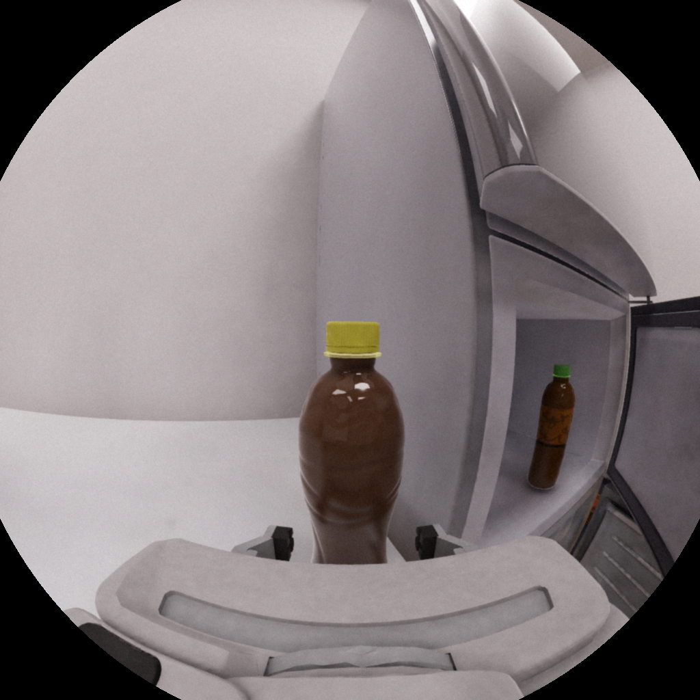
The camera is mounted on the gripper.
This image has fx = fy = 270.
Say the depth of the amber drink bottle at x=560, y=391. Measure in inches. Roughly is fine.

I'd estimate 13 inches.

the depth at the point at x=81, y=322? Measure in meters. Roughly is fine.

0.44 meters or so.

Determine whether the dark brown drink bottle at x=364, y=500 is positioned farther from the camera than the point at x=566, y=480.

no

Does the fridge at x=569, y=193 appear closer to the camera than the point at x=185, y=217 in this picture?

yes

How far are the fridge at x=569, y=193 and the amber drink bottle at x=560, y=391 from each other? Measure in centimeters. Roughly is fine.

It's about 33 centimeters.

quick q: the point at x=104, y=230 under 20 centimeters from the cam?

no

